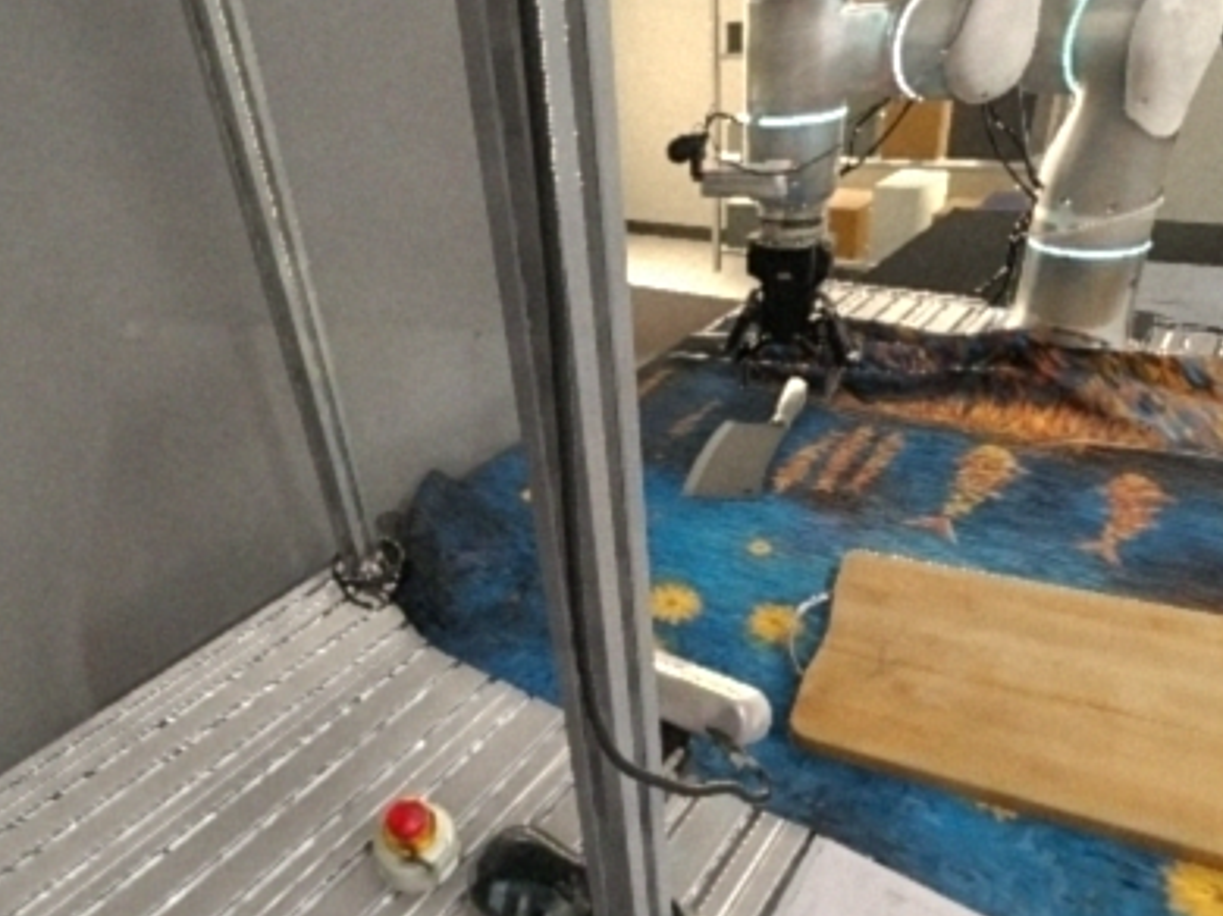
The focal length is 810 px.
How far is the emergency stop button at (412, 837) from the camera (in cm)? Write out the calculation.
Real size ≈ 5.6 cm
Opposite edges: (400, 800), (429, 887)
Size in the image = √((429 − 400)² + (887 − 800)²) = 92 px
Depth = focal length × real size ÷ size in the image = 810 × 5.6 ÷ 92 = 49.3 cm
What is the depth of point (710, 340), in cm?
123.4
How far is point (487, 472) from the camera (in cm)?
97.8
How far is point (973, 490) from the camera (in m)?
0.848
